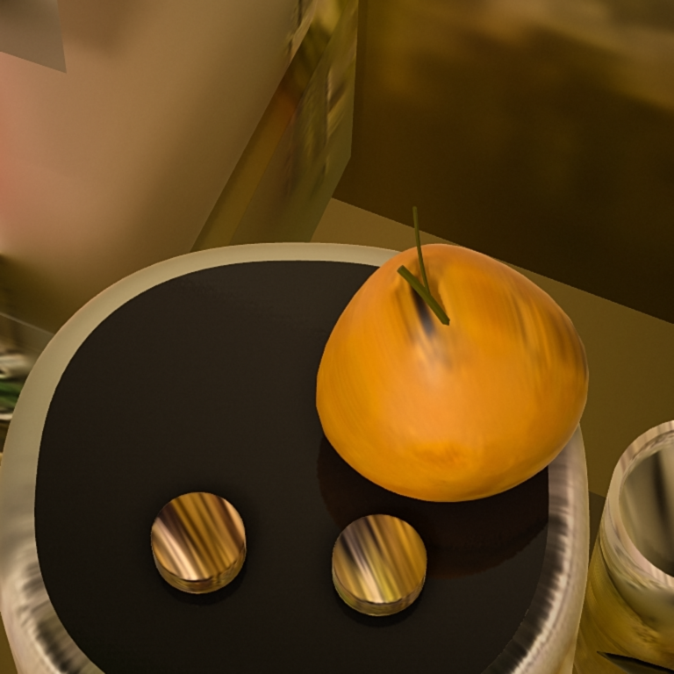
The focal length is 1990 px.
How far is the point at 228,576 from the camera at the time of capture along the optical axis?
720 mm

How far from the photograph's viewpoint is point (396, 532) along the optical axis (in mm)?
719

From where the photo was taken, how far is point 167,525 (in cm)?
72.0

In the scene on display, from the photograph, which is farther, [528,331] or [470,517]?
[470,517]

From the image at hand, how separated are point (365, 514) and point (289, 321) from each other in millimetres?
86

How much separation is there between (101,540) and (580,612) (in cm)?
18.0

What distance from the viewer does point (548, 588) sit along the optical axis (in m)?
0.726

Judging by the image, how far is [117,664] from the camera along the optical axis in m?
0.711

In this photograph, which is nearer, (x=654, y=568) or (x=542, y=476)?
(x=542, y=476)

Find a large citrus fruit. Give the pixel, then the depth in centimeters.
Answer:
(437,401), 67.7 centimeters

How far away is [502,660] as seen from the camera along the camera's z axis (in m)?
0.712

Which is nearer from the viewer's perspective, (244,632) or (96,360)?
(244,632)

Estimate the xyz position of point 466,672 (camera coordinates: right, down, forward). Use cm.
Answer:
(4.6, 12.0, 71.0)

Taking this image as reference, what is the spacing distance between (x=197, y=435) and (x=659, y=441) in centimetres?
21.6

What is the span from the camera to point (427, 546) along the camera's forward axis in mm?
732

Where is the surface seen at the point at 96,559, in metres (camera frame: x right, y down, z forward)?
(-0.088, 0.082, 0.729)

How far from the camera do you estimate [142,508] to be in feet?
2.424

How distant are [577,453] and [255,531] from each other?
0.415 feet
